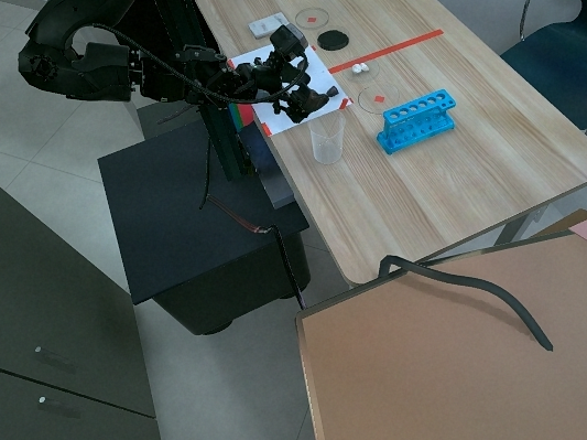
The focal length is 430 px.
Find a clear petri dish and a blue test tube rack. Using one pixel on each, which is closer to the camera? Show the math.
Clear petri dish: at (360, 78), depth ≈ 104.5 cm
Blue test tube rack: at (434, 121), depth ≈ 93.8 cm
Depths: 93.8 < 104.5
Closer: blue test tube rack
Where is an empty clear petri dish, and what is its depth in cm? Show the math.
Pixel: (372, 103)
Edge pixels: (358, 97), (399, 97)
Span in pixels = 399 − 358 = 41 px
Physical span ≈ 9.7 cm
Distance from the camera = focal length × physical span ÷ span in pixels = 430 × 9.7 ÷ 41 = 101.7 cm
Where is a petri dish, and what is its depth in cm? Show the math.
Pixel: (339, 34)
Edge pixels: (316, 38), (349, 38)
Span in pixels = 349 − 316 = 33 px
Physical span ≈ 8.9 cm
Distance from the camera = focal length × physical span ÷ span in pixels = 430 × 8.9 ÷ 33 = 116.0 cm
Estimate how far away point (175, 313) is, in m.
1.213
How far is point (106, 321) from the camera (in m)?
1.255
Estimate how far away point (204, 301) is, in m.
1.230
